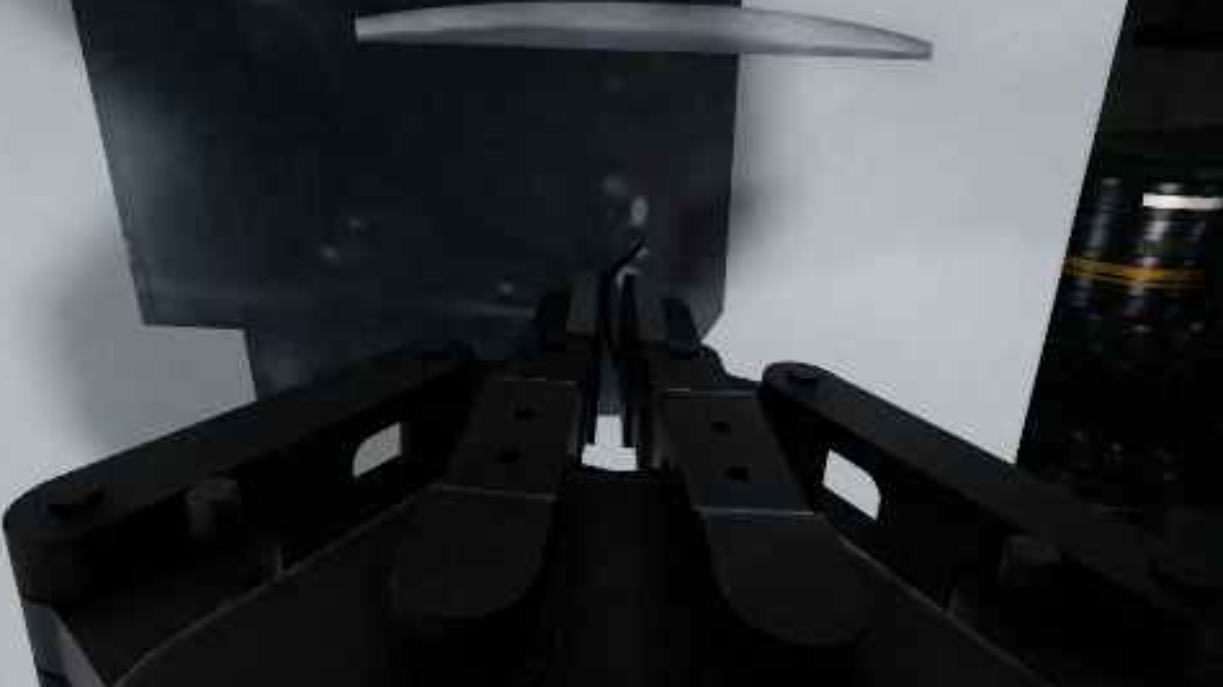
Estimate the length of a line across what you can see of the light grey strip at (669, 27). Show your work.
Real size ≈ 12.5 cm
Endpoints: (368, 17), (913, 36)
Size in pixels = √((913 - 368)² + (36 - 17)²) = 545 px
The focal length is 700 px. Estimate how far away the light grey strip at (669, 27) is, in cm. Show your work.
Distance from the camera = focal length × real size / size in pixels = 700 × 12.5 / 545 = 16.1 cm
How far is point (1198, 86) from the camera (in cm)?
83.8
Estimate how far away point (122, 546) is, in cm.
7.1
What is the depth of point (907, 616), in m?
0.065
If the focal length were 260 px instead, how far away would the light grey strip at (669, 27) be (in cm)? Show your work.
Distance from the camera = focal length × real size / size in pixels = 260 × 12.5 / 545 = 6.0 cm
